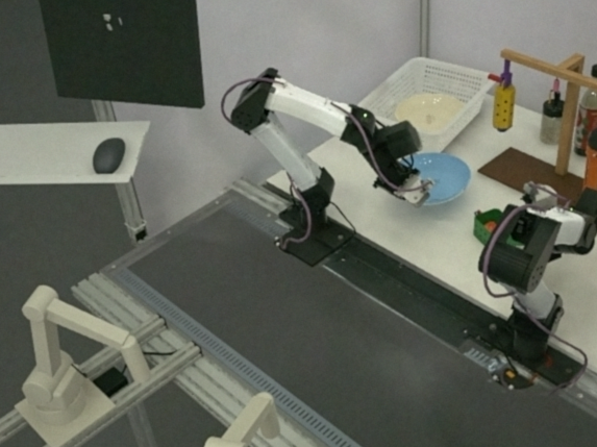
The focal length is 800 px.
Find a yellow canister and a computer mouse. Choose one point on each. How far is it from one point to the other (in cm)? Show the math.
Yellow canister: pixel (506, 99), depth ≈ 192.9 cm
Computer mouse: pixel (105, 154), depth ≈ 160.5 cm
Difference across the image ≈ 90.7 cm
Depth difference = 192.9 - 160.5 = 32.4 cm
Distance = √(difference across the image² + depth difference²) = √(90.7² + 32.4²) = 96.3 cm
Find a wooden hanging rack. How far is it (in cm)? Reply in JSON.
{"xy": [511, 174], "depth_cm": 204.6}
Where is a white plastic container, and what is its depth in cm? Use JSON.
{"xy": [444, 138], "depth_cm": 212.5}
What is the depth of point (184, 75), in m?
1.560
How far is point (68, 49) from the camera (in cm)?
161.2
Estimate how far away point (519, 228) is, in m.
1.327
